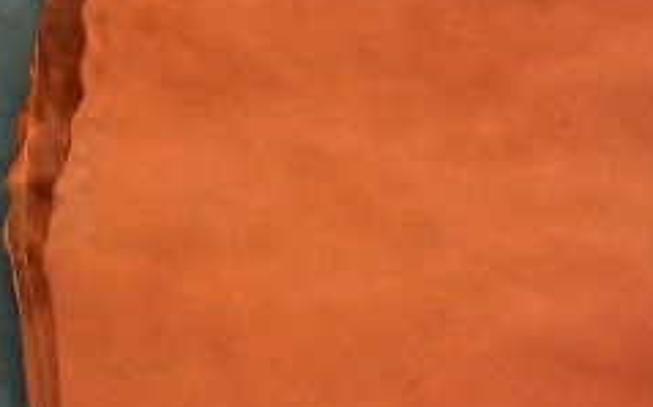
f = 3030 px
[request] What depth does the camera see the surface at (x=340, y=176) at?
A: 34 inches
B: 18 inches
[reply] B: 18 inches
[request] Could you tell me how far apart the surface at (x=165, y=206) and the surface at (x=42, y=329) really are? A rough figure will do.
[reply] 1 inch.
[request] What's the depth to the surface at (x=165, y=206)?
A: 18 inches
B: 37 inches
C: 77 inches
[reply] A: 18 inches
